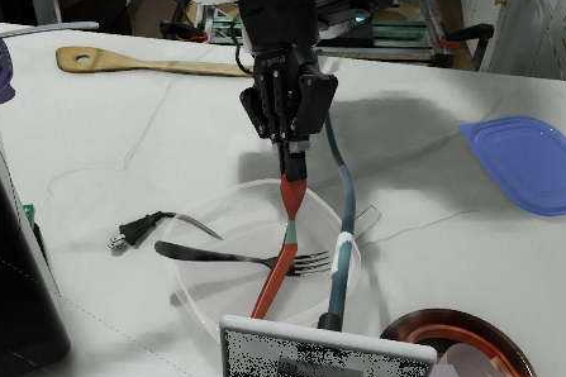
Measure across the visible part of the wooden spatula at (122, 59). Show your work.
Actual size: about 24.8 cm
Endpoints: (55, 58), (229, 63)
Size in the image = sqrt((229 - 55)^2 + (63 - 58)^2) = 174 px
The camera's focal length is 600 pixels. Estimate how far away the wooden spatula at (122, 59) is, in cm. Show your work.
Distance from the camera = focal length * actual size / size in the image = 600 * 24.8 / 174 = 85.5 cm
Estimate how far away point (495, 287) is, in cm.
58.7
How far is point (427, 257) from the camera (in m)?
0.613
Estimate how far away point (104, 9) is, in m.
2.138
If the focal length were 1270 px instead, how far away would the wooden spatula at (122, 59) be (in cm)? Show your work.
Distance from the camera = focal length * actual size / size in the image = 1270 * 24.8 / 174 = 181.0 cm
